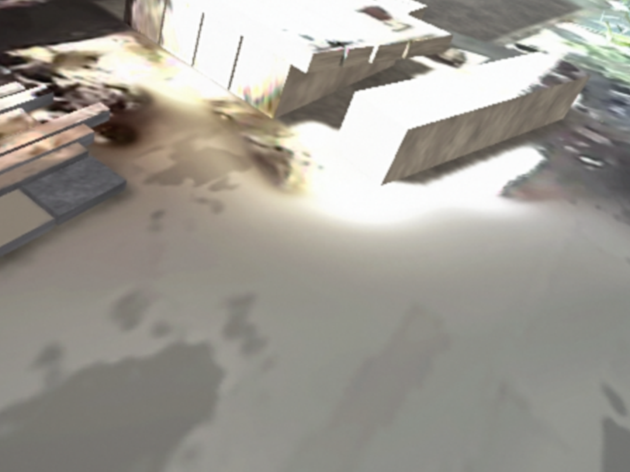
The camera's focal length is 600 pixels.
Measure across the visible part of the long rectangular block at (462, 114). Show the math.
Actual span: about 10.4 cm
Opposite edges: (447, 71), (476, 150)
Span in pixels = sqrt((476 - 447)^2 + (150 - 71)^2) = 84 px
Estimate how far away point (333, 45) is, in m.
0.659
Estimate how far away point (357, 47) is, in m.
0.671
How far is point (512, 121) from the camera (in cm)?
76.7
